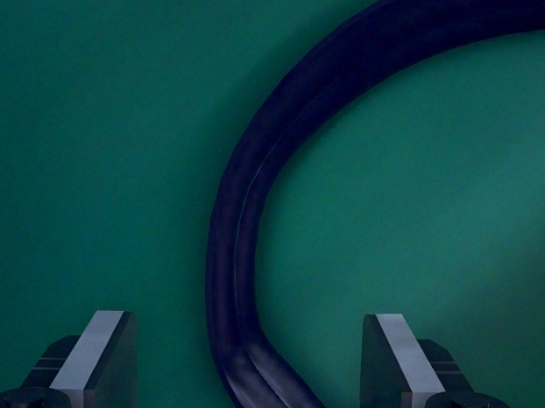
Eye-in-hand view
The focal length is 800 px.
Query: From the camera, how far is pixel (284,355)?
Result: About 19.2 cm
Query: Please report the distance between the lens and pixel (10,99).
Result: About 18.5 cm
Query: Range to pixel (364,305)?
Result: About 19.2 cm
